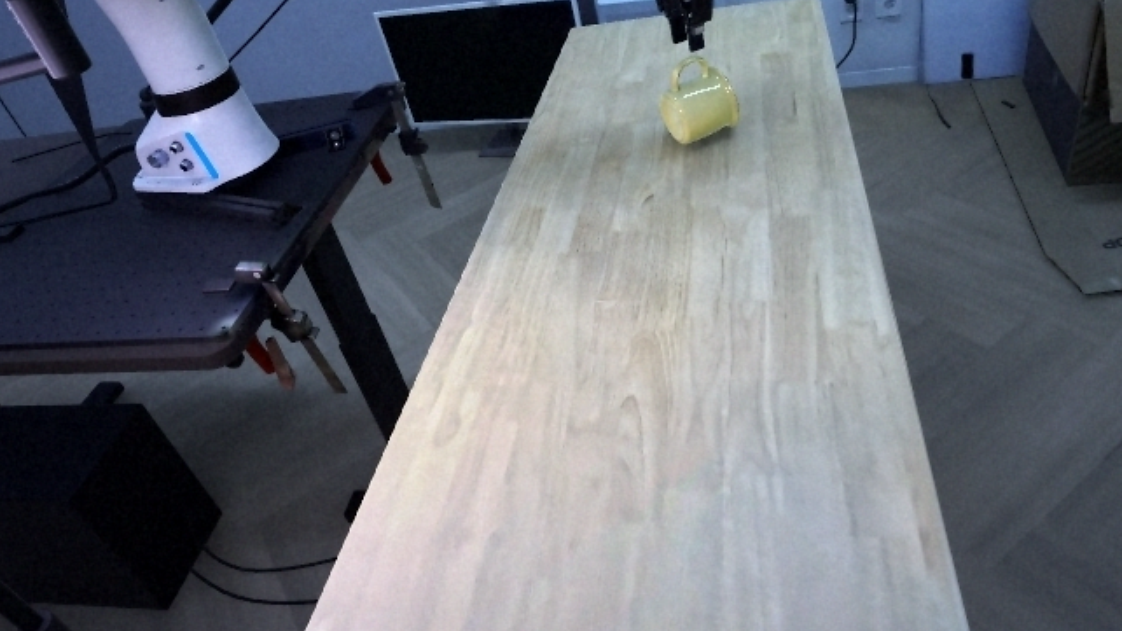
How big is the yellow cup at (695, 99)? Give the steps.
Actual span: about 11.4 cm
Endpoints: (681, 61), (709, 134)
Span in the image = sqrt((709 - 681)^2 + (134 - 61)^2) = 78 px
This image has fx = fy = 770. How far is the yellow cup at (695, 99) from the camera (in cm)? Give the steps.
Distance = focal length * actual span / span in the image = 770 * 11.4 / 78 = 112.5 cm
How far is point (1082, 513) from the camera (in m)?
1.292
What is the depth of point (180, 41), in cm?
103.3
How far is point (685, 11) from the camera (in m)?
1.057
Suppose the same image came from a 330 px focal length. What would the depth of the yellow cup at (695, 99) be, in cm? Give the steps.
Distance = focal length * actual span / span in the image = 330 * 11.4 / 78 = 48.2 cm
